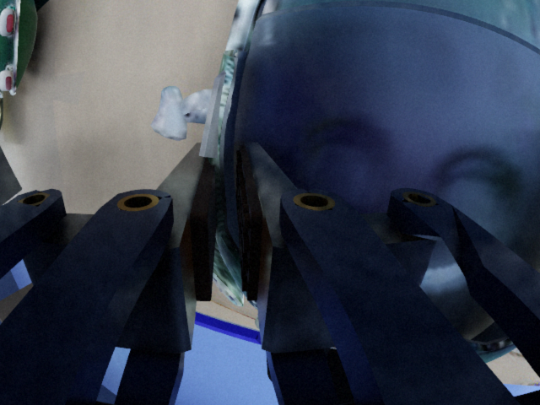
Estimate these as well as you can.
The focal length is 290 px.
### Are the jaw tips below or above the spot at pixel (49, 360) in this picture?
Above.

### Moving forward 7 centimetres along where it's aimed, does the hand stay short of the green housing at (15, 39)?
Yes.

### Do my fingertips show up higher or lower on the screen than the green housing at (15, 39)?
Lower.

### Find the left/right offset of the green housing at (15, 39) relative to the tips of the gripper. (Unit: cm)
Left 17.7 centimetres.

